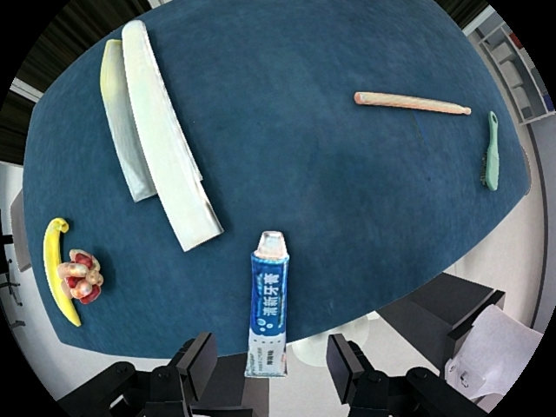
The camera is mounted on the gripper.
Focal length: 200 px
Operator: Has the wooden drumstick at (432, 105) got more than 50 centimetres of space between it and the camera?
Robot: no
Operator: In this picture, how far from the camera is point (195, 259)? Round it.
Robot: 20 centimetres
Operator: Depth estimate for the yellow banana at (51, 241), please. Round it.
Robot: 17 centimetres
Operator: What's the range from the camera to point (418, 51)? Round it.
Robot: 21 centimetres
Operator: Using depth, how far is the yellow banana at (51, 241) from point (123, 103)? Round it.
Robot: 24 centimetres
